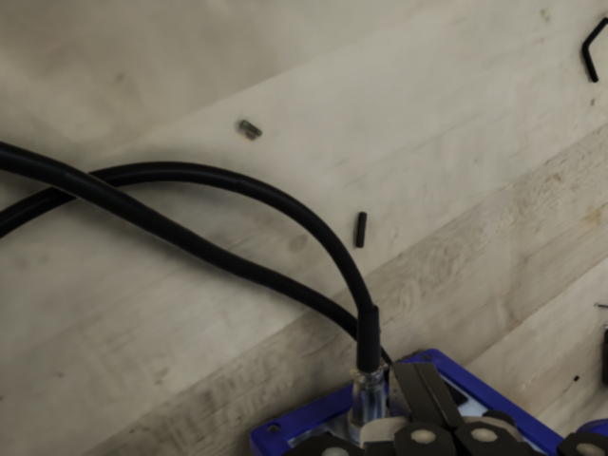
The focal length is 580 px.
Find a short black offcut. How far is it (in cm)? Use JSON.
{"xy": [360, 240], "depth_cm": 22.3}
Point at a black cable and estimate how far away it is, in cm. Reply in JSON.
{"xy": [160, 223], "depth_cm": 16.1}
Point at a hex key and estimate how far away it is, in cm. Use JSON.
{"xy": [602, 22], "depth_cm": 26.0}
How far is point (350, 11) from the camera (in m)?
0.188
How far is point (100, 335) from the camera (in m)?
0.180
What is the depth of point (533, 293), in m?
0.315
